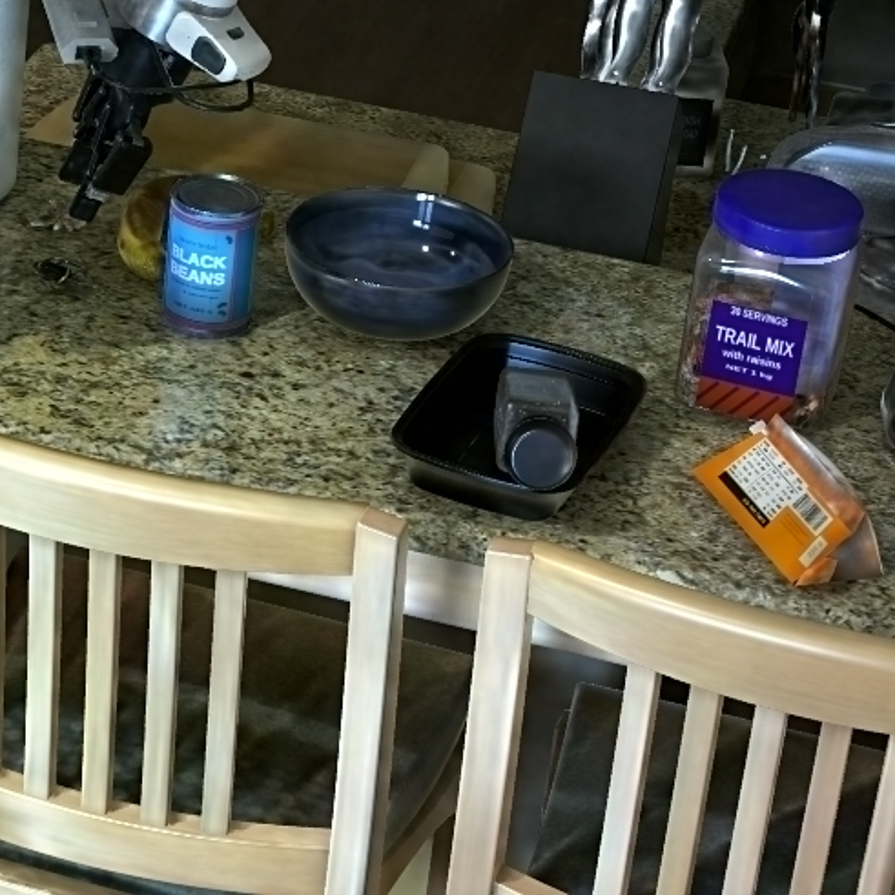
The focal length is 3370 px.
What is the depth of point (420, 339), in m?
2.710
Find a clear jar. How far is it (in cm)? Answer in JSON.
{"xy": [799, 319], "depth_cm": 258.1}
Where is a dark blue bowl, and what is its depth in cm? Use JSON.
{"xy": [445, 248], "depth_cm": 281.4}
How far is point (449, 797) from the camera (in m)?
2.895
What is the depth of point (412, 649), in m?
2.946
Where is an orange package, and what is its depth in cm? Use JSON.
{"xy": [817, 502], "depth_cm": 247.0}
